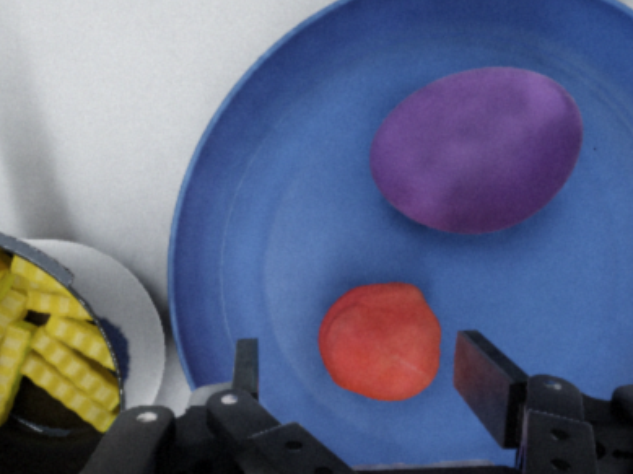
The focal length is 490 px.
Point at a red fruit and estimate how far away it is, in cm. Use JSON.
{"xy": [383, 323], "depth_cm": 19.0}
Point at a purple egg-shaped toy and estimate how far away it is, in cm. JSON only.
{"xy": [524, 157], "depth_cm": 16.9}
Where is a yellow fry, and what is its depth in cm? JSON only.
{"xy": [10, 277], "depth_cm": 22.0}
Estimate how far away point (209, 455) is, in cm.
11.6
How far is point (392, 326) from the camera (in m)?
0.188
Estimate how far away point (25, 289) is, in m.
0.227
